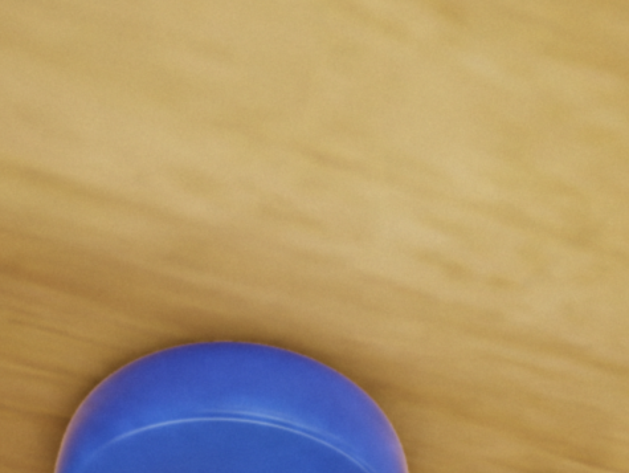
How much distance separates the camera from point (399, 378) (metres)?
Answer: 0.089 m
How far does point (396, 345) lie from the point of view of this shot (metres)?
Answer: 0.087 m
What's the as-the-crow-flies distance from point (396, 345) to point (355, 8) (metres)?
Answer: 0.036 m
